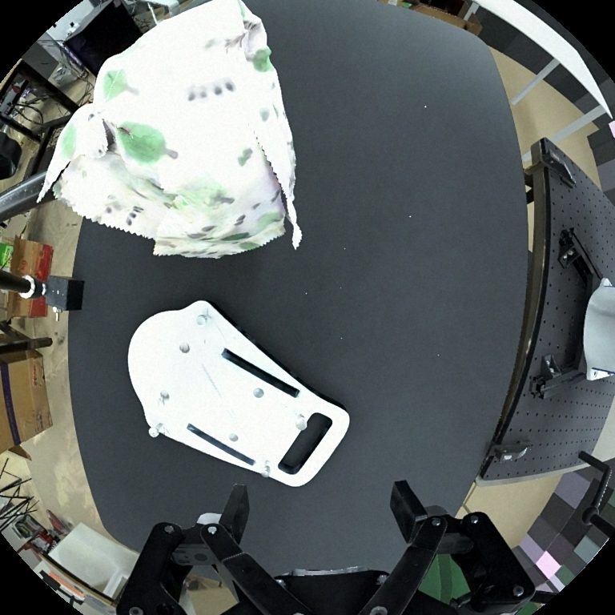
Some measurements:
**Guess how far the black clamp located at x=58, y=287 is from the lens.**
Depth: 25.6 cm.

**Compared with the white cloth located at x=215, y=83, is the point at x=263, y=470 closer to the camera? (Y/N)**
N.

**Tell me how far it is between the black clamp located at x=58, y=287 and the white cloth located at x=215, y=83.**
It comes to 39.0 cm.

**Report the depth value at the point at x=512, y=226.**
Depth: 29.2 cm.

**Guess how far the point at x=296, y=279 is from the lens.**
Depth: 29.3 cm.

